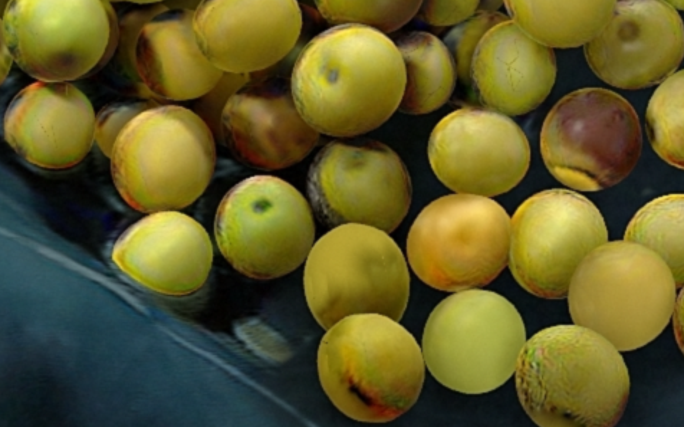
Looking at this photo, what's the depth of the surface at x=566, y=253? Answer: 1.67 m
Report the point-to-point distance between the surface at x=525, y=273 and the surface at x=76, y=151. Answer: 0.14 m
Work out how far the surface at x=381, y=10 is from the surface at x=280, y=199. Answer: 0.07 m
